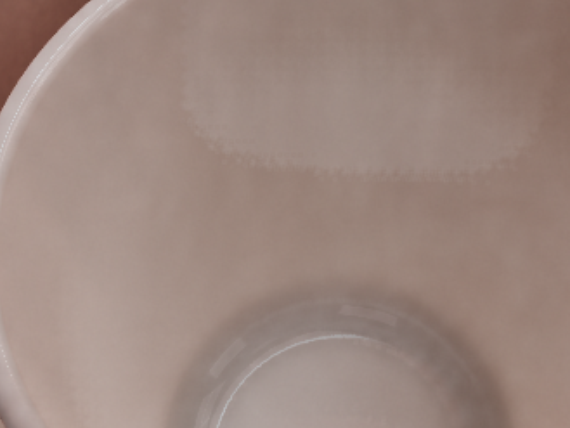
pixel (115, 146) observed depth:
12.2 centimetres
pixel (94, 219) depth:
12.5 centimetres
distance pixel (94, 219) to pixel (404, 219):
5.7 centimetres
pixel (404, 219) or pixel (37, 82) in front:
pixel (37, 82)
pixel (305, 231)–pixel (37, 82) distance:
7.4 centimetres
